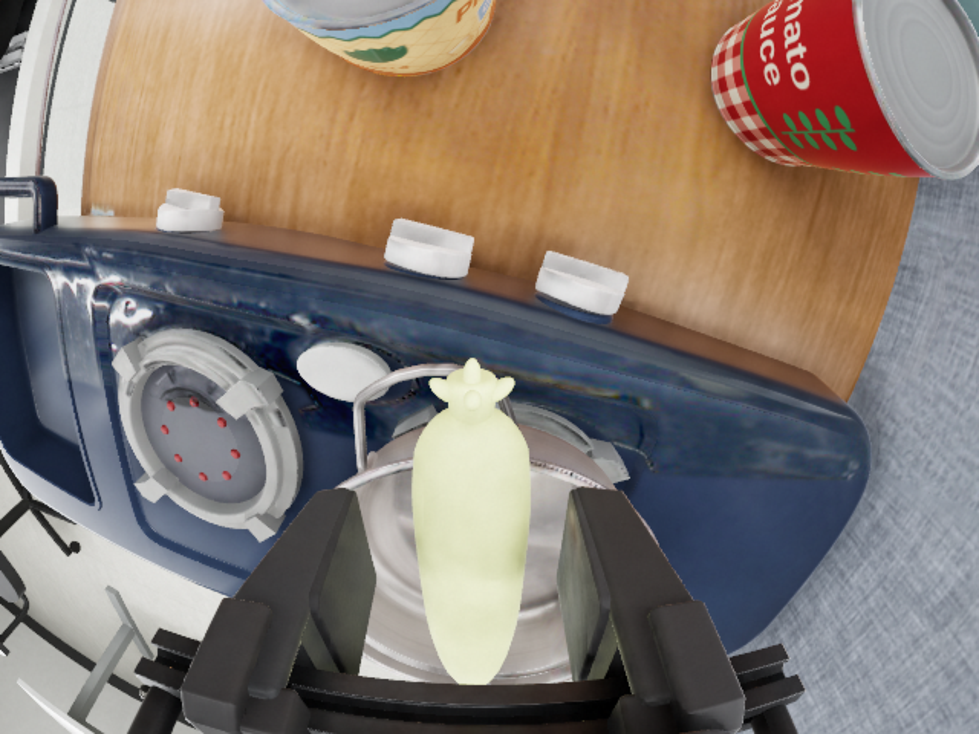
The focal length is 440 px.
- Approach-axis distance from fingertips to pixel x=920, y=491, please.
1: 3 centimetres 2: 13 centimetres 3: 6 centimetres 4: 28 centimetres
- 1
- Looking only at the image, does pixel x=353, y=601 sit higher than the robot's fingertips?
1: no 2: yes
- 1
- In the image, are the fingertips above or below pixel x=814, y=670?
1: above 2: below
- 1
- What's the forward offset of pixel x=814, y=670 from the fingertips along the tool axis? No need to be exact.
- 1 centimetre.
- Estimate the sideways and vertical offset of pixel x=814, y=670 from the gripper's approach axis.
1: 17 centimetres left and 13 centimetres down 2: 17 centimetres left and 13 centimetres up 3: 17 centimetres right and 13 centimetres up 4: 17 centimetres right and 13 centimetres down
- 4
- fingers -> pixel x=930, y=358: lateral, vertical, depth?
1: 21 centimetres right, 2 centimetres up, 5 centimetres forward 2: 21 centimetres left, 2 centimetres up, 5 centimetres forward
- 1
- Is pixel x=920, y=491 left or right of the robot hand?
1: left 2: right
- 2
